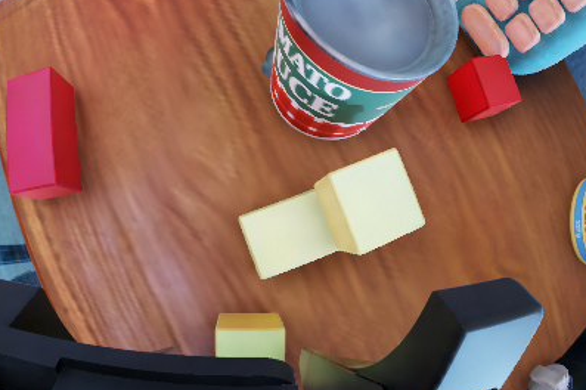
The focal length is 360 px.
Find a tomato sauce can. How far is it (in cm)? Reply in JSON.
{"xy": [323, 64], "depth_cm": 11.4}
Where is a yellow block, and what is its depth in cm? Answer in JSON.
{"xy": [300, 243], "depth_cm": 14.3}
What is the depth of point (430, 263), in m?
0.17
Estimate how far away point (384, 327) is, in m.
0.16
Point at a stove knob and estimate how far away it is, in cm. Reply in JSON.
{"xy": [555, 378], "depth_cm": 12.3}
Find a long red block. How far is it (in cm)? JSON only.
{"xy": [56, 167], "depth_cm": 15.0}
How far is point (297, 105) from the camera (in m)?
0.16
